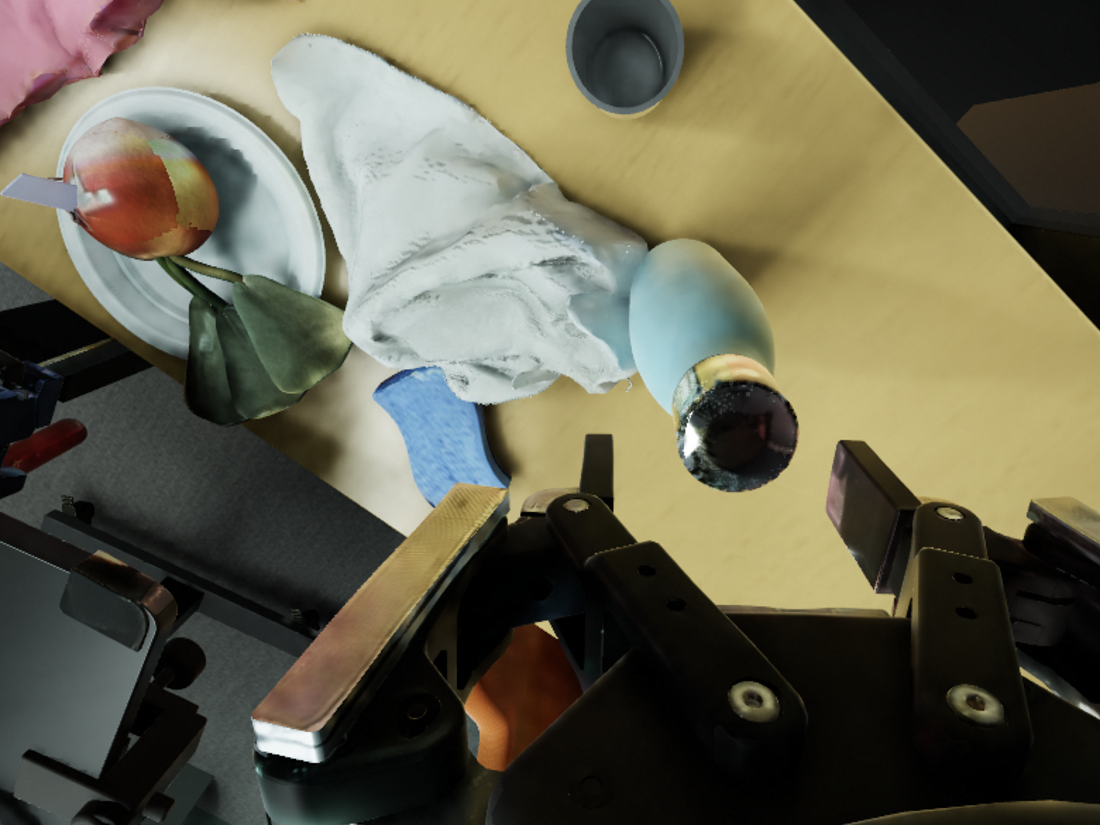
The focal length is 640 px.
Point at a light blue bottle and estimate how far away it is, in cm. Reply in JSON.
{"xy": [687, 318], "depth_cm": 25.1}
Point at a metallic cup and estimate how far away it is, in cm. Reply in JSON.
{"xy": [635, 23], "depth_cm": 37.0}
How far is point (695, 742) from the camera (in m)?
0.076
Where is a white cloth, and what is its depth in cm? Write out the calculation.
Location: (483, 282)
Endpoints: (356, 346), (513, 142)
Size in the image = √((513 - 356)² + (346 - 142)²) = 257 px
Real size ≈ 16.2 cm
Depth = focal length × real size / size in the image = 640 × 16.2 / 257 = 40.3 cm
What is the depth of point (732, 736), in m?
0.069
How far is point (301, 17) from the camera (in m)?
0.384
